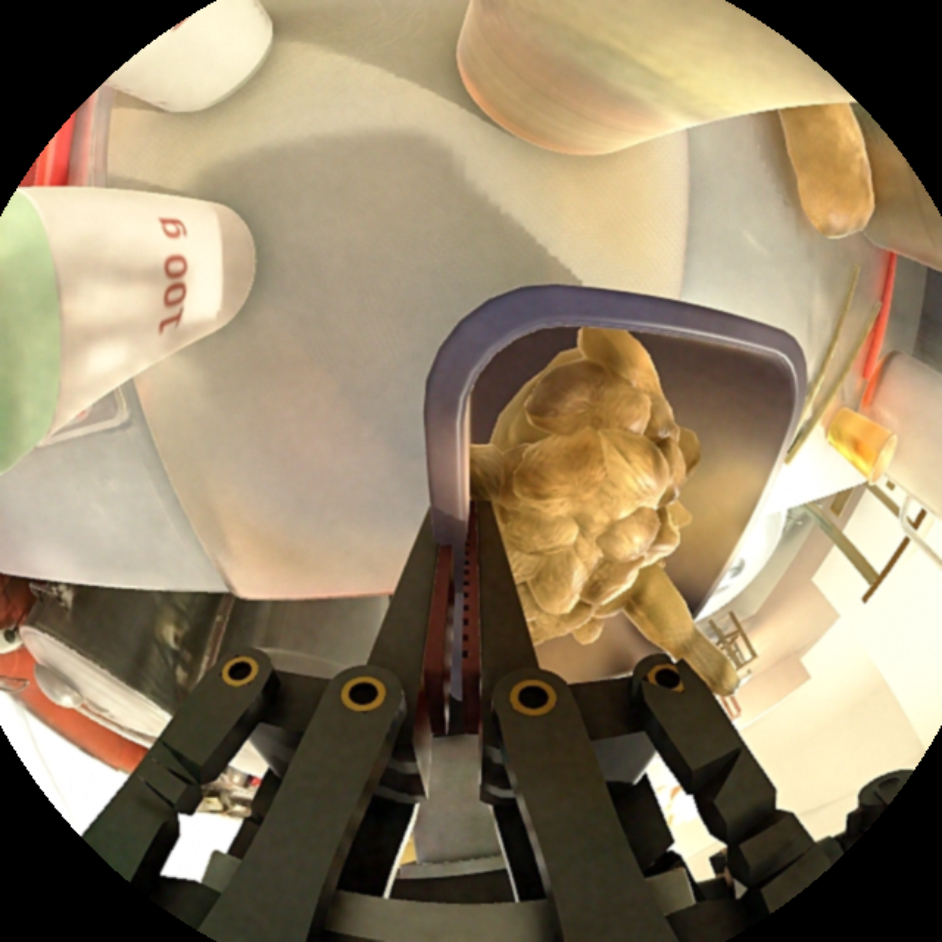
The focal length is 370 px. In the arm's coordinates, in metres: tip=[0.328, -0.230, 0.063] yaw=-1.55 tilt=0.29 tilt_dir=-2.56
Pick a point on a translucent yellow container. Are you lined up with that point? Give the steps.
Translucent yellow container: at (861, 454)
Where the gripper would land: (441, 433)
Offset right in the picture ≈ 0.392 m
Offset up in the picture ≈ -0.021 m
Picture right, in the arm's axes = (cos(yaw), sin(yaw)) = (cos(-1.55), sin(-1.55)) = (0.021, -1.000)
Picture up, in the arm's axes = (-sin(yaw), cos(yaw)) = (1.000, 0.021)
Move = offset right × picture right + offset up × picture up = 0.392 × (0.021, -1.000) + (-0.021) × (1.000, 0.021) = (-0.013, -0.392) m
Goal = tip + move = (0.328, -0.230) + (-0.013, -0.392) = (0.315, -0.622) m
Distance to move = √((-0.013)² + (-0.392)²) = 0.392 m
Lined up (within 0.02 m)? 0.392 ≥ 0.02, so no
